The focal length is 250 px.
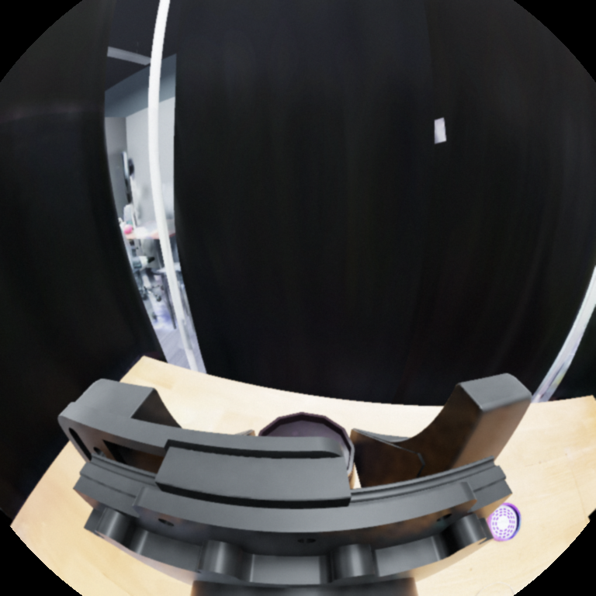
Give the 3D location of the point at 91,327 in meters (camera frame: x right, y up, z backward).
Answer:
(-0.457, -0.064, -0.427)

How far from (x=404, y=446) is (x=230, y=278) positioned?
0.64 meters

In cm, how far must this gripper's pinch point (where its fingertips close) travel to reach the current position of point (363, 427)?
29.9

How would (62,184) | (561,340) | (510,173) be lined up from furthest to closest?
(561,340) → (510,173) → (62,184)

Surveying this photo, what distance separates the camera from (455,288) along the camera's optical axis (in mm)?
565

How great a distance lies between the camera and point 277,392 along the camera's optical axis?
46.2cm

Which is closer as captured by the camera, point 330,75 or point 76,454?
point 76,454

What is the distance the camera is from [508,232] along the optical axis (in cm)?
44.9

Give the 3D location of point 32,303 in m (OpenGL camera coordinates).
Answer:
(-0.479, -0.009, -0.275)

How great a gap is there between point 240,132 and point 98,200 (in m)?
0.36

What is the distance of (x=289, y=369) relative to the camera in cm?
80.9

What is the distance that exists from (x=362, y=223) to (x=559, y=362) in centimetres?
78.0

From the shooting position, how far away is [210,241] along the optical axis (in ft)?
1.97

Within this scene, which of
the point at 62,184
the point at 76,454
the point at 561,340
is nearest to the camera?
the point at 76,454

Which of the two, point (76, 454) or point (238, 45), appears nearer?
point (76, 454)

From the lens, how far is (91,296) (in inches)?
17.10

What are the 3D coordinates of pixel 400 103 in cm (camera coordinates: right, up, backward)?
(19.5, 36.9, -35.4)

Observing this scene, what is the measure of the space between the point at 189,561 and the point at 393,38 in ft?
2.09

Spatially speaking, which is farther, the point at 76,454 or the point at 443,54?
the point at 443,54

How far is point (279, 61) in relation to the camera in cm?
35.9

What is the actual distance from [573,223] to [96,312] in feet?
3.95

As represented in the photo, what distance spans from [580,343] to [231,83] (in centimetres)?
111.5

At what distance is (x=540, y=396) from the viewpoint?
0.53 meters

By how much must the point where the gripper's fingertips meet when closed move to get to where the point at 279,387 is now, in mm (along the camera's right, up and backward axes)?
(-68, -236, -729)

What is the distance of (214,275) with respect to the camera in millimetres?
658

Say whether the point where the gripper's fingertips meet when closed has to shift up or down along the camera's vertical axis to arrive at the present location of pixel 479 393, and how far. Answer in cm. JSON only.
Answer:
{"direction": "up", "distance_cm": 6.5}

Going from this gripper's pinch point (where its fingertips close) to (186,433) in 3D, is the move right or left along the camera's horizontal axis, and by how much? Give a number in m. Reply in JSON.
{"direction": "left", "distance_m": 0.021}
